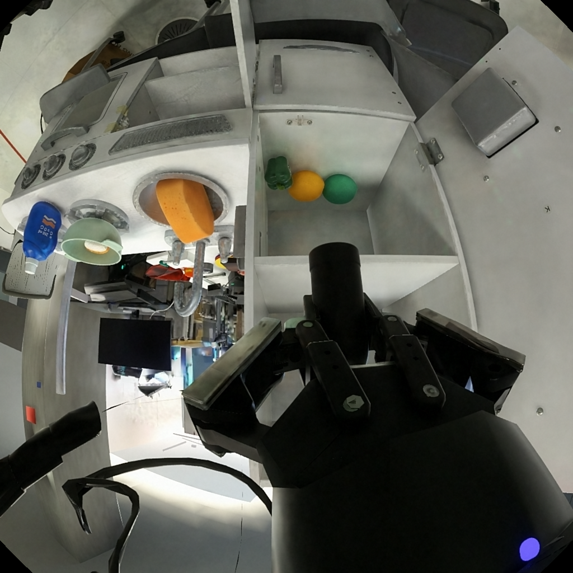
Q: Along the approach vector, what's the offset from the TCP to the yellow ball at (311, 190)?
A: 12.5 in
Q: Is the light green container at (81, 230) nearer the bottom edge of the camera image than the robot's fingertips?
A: no
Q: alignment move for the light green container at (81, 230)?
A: left by 13.9 in / up by 1.5 in
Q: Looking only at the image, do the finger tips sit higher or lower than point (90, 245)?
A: lower
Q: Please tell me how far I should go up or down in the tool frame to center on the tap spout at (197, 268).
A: down by 2.7 in
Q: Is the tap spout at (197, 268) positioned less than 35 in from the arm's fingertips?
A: yes
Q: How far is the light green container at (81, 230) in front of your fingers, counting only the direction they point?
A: 7.3 in
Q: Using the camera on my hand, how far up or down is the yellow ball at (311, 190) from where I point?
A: up by 2.8 in
